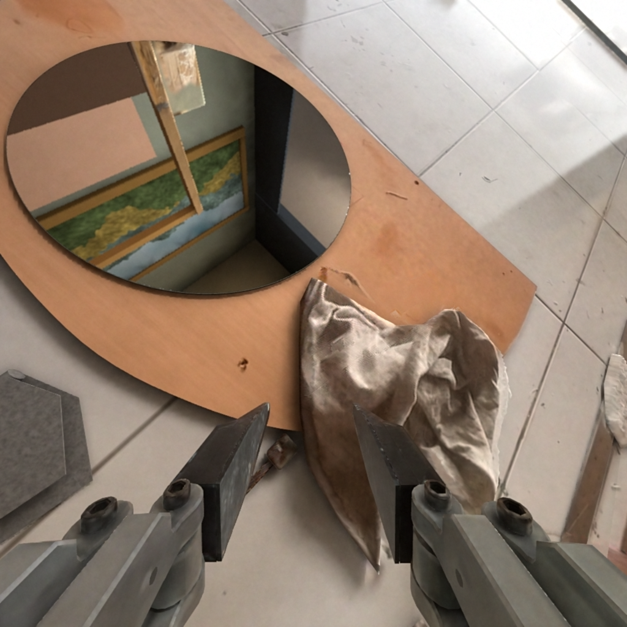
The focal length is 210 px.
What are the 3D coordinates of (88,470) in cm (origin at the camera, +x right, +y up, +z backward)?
(-15.9, -11.1, -15.1)

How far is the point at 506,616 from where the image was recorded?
0.084 ft

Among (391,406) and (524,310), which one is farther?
(524,310)

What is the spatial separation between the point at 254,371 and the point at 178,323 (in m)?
0.076

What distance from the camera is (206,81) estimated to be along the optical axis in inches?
9.87

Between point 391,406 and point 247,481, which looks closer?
point 247,481

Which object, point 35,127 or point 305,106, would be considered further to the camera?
point 305,106

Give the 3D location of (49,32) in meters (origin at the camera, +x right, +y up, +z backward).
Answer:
(-0.273, 0.290, -0.220)

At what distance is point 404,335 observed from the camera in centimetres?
19.7

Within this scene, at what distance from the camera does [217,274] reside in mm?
197

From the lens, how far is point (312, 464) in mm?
174

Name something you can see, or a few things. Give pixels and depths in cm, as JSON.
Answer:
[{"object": "round mirror", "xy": [137, 149], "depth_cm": 20.8}, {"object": "long flat strip", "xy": [597, 452], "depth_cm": 26.9}, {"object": "long thin dark rod", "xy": [282, 457], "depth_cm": 17.5}]

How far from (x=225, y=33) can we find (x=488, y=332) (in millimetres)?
519

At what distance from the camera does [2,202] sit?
17.2 cm

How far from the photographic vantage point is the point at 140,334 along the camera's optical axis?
17.3 centimetres

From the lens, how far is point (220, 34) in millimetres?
280

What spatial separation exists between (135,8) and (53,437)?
46.5 centimetres

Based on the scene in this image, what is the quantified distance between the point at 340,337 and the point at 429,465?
0.136m
